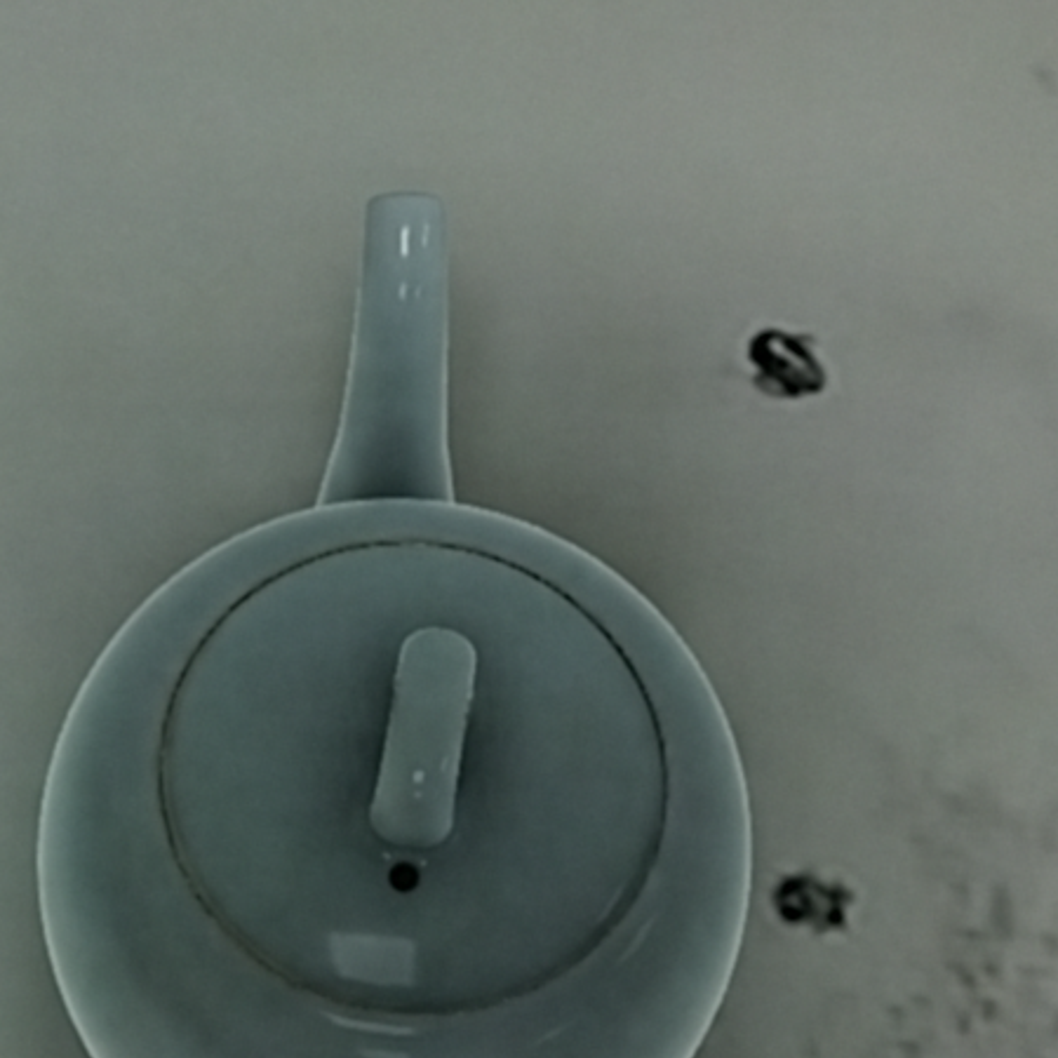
Set the gripper width for the pale blue teaware seen at <349, 748>: how wide is it? Report lengths in metres. A rough figure will do. Tell me briefly. Answer: roughly 0.05 meters
Depth reading at the pale blue teaware seen at <349, 748>? Report lengths in metres. A rough figure will do. Tell me briefly. Answer: About 0.21 meters from the camera.
